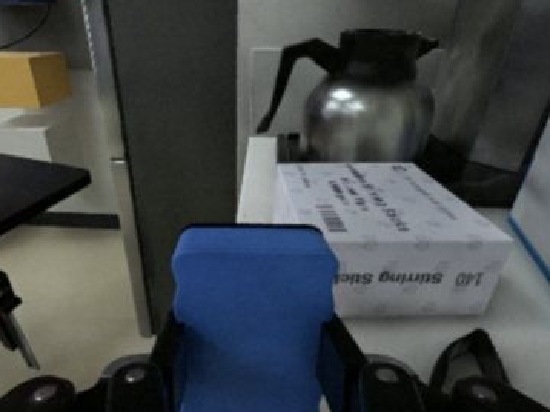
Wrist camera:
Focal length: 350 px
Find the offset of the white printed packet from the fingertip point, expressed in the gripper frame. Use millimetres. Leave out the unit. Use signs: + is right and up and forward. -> 92, 11, 112
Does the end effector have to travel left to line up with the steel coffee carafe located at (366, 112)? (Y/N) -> N.
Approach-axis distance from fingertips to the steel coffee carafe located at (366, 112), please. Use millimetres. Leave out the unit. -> 284
